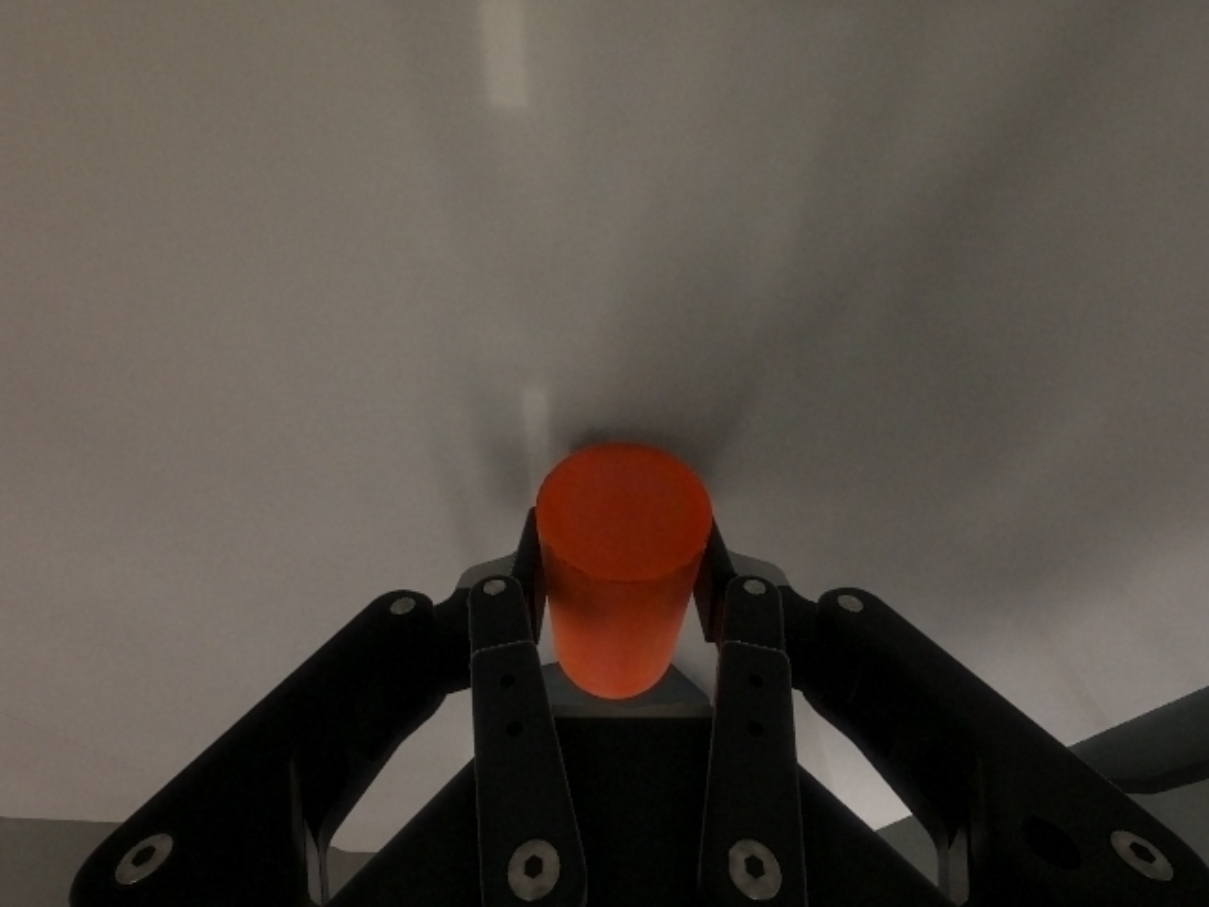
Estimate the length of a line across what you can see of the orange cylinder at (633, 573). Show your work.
True span ≈ 4.2 cm
Edge pixels: (540, 545), (691, 591)
Span in pixels = √((691 - 540)² + (591 - 545)²) = 158 px
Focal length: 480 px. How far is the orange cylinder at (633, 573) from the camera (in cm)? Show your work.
Distance = focal length · true span / span in pixels = 480 · 4.2 / 158 = 12.8 cm
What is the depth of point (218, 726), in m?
0.369
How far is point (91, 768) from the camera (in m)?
0.474
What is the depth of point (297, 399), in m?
0.145
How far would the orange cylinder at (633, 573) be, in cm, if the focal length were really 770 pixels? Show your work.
Distance = focal length · true span / span in pixels = 770 · 4.2 / 158 = 20.5 cm
